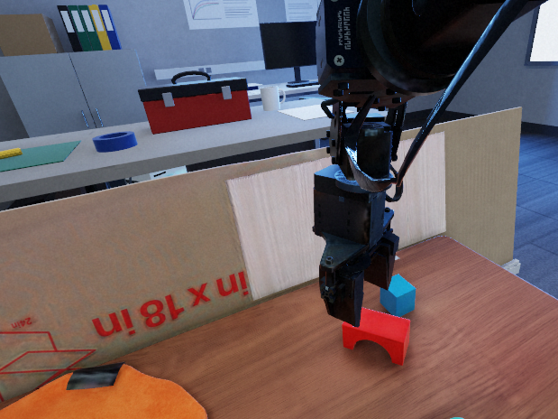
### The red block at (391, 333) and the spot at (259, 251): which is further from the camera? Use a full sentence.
Ranking the red block at (391, 333) and the spot at (259, 251) by depth, the farther comes out as the spot at (259, 251).

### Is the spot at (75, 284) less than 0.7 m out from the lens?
yes

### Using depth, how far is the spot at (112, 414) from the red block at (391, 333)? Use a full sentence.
The segment joining the spot at (112, 414) and the red block at (391, 333) has a length of 0.25 m.

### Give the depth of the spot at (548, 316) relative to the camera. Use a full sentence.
The distance between the lens and the spot at (548, 316) is 0.29 m.

